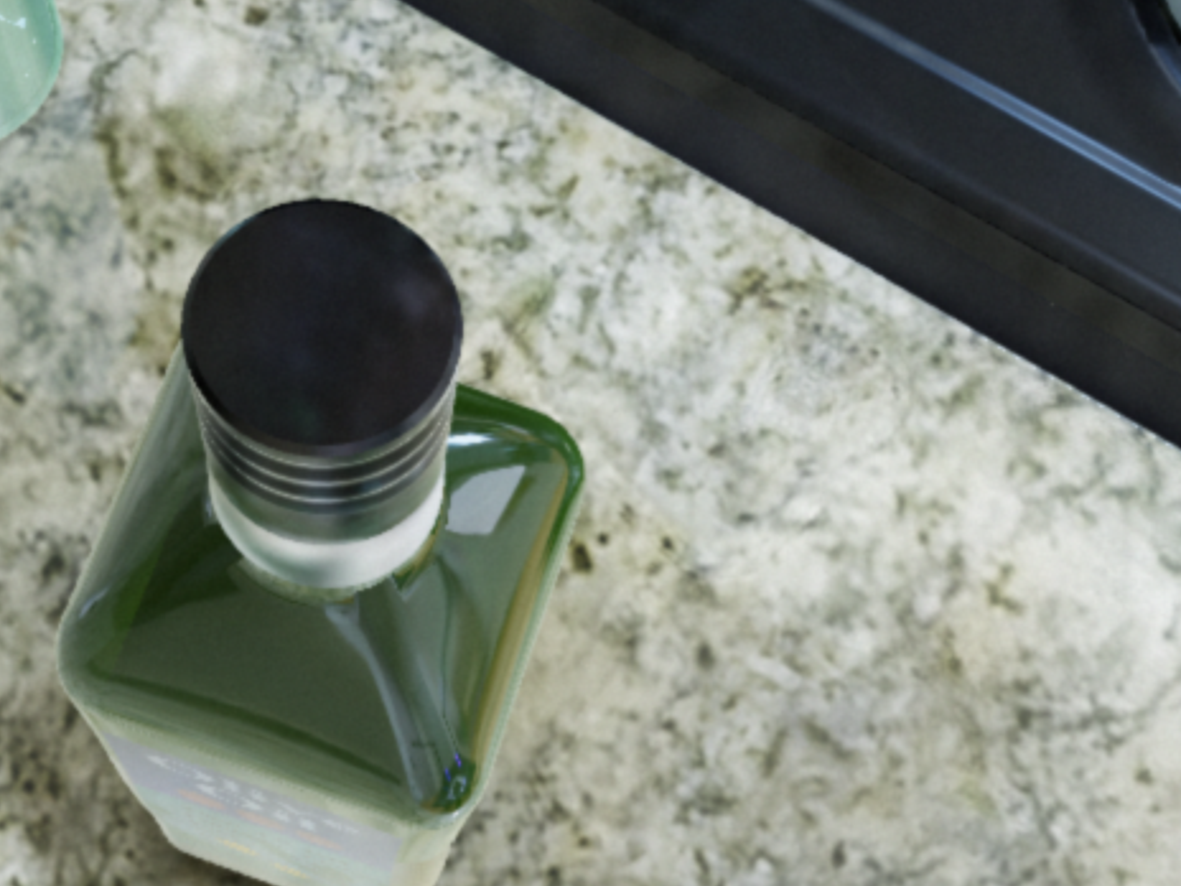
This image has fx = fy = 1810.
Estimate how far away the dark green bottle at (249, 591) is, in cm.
27.5
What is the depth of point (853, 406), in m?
0.533
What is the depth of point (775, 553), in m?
0.518
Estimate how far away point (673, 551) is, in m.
0.516
